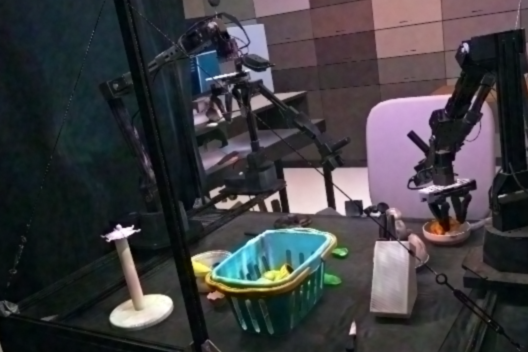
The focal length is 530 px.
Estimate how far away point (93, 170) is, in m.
1.559
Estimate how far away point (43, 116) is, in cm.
135.8
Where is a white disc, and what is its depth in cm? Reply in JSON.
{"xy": [146, 315], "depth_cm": 114.1}
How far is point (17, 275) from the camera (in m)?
1.297
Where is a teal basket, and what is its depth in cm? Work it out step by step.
Pixel: (293, 242)
Edges: (233, 314), (333, 235)
Span in pixels = sqrt((333 - 233)^2 + (314 - 235)^2) = 127 px
Real span ≈ 26.2 cm
Depth = focal length * real span / span in pixels = 530 * 26.2 / 127 = 109.3 cm
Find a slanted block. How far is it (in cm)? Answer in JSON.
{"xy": [390, 277], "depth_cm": 100.6}
